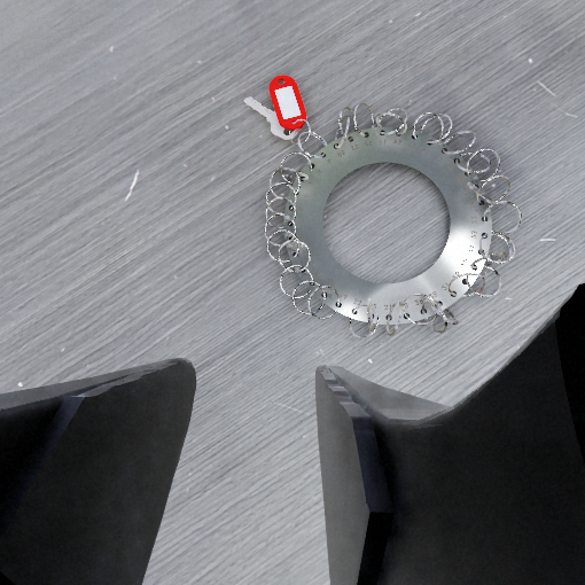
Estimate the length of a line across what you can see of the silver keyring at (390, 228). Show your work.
Real span: about 14.8 cm
Opposite edges: (378, 324), (406, 112)
Span in pixels = sqrt((406 - 378)^2 + (324 - 112)^2) = 214 px
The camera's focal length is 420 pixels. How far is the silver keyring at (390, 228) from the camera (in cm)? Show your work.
Distance from the camera = focal length * real span / span in pixels = 420 * 14.8 / 214 = 29.0 cm
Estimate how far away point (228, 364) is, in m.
0.279
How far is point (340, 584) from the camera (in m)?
0.063
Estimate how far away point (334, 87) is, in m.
0.316
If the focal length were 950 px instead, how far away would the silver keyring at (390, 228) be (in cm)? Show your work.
Distance from the camera = focal length * real span / span in pixels = 950 * 14.8 / 214 = 65.7 cm
